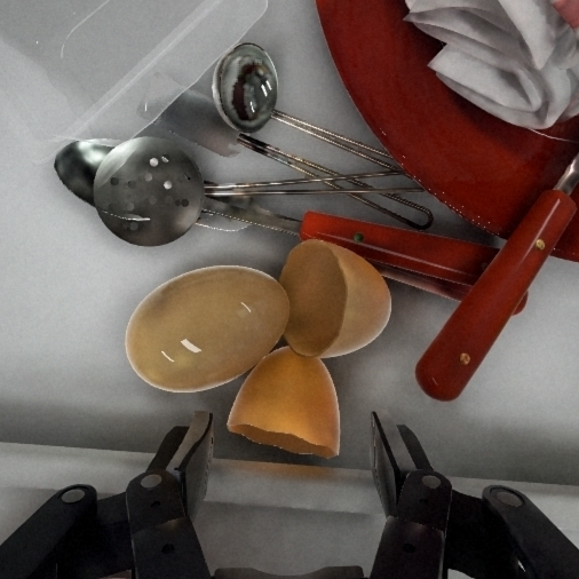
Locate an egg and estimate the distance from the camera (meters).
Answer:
[222,315], 0.150 meters

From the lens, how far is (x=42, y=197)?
189mm

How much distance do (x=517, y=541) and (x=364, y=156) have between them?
140 mm

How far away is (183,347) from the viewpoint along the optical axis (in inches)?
5.84

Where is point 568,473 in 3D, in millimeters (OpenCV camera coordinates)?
(121, 78, 199)

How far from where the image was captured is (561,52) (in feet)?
0.424

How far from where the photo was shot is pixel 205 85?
0.184 m

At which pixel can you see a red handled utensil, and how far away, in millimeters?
[434, 370], 147 millimeters

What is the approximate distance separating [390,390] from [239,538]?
0.088 metres

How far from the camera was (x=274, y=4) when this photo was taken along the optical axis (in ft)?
0.593

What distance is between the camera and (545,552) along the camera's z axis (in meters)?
0.100

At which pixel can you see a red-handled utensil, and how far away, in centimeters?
(470,264), 16.7 centimeters

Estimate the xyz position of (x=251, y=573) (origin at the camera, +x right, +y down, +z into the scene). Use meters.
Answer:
(-0.008, 0.058, 0.099)

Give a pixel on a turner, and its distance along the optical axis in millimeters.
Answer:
[199,121], 183 millimeters

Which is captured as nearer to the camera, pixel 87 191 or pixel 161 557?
pixel 161 557

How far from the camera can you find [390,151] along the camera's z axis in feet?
0.533

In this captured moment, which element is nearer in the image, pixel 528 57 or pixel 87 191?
pixel 528 57

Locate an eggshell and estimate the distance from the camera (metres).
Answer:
(322, 316), 0.190 metres

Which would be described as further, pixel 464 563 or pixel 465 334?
pixel 465 334

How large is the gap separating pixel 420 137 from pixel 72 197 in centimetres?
15.0

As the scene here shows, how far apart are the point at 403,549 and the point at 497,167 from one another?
13.9cm

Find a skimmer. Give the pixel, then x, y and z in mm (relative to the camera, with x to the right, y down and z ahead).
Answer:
(132,165), at (-66, -53, 179)

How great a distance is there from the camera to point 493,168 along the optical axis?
6.66 inches
